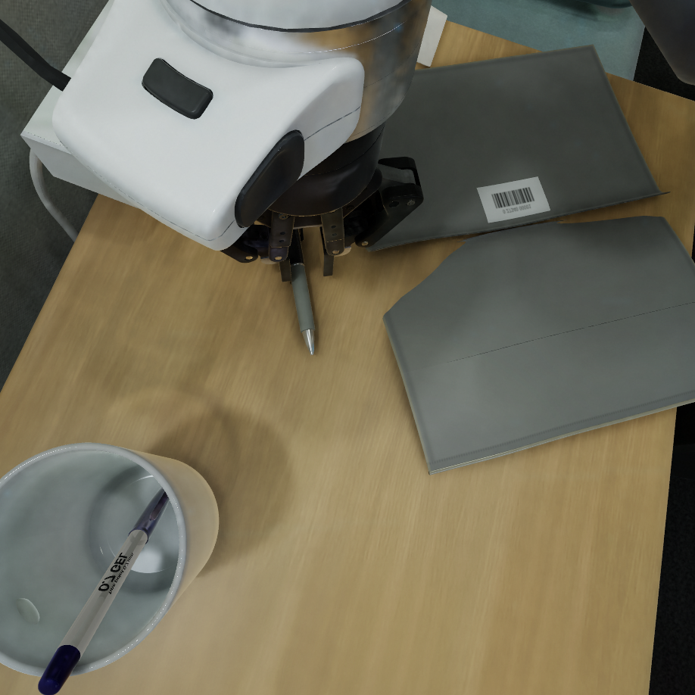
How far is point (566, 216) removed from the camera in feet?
1.337

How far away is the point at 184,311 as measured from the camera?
13.86 inches

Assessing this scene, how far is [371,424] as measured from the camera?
0.346m

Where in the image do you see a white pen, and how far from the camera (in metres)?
(108,591), 0.214 metres

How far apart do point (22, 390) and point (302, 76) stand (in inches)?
11.92

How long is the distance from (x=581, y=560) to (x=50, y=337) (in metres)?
0.405

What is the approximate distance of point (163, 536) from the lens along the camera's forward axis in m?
0.306

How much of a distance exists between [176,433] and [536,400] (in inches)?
10.16

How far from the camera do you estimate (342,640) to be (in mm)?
308

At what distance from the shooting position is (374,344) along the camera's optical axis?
1.184ft

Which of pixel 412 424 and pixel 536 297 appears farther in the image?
pixel 536 297

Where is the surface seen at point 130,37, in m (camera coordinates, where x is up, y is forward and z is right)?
(0.090, 0.140, -0.063)

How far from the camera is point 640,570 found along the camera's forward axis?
1.114 ft

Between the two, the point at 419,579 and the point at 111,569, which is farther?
the point at 419,579

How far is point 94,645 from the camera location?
0.686ft

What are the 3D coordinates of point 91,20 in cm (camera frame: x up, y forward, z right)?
(29.8, 43.7, -23.3)

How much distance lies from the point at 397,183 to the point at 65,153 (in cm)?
20.0

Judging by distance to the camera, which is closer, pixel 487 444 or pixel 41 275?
pixel 487 444
